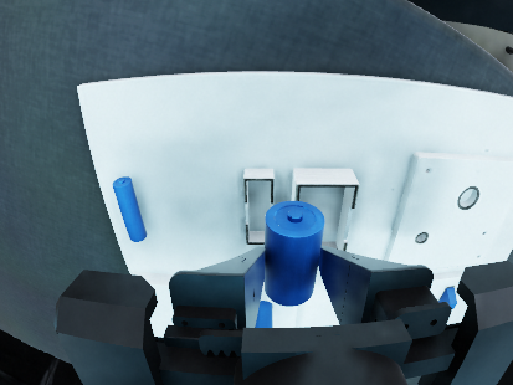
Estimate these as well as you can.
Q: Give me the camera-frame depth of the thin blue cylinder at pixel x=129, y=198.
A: 20 centimetres.
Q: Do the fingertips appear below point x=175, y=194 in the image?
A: Yes.
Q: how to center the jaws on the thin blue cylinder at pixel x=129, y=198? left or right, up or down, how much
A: 11 centimetres left, 2 centimetres up.
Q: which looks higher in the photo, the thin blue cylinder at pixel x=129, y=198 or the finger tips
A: The thin blue cylinder at pixel x=129, y=198.
